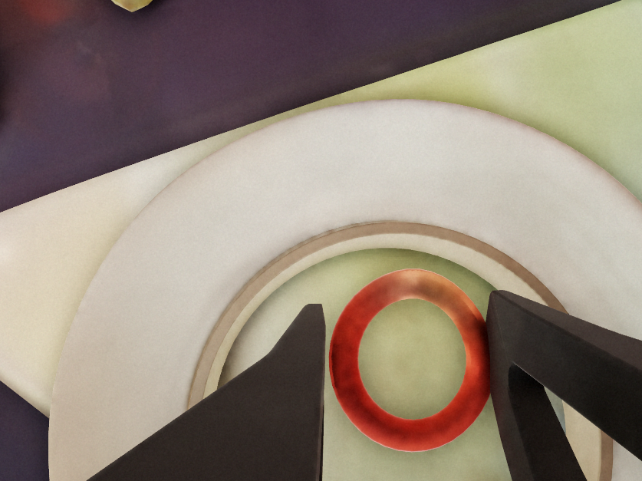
the red plastic ring at (x=462, y=312) → point (x=436, y=417) length - 0.020 metres
the red plastic ring at (x=462, y=312) range from camera - 0.122 metres
farther one between point (x=624, y=468) and point (x=29, y=399) - point (x=29, y=399)
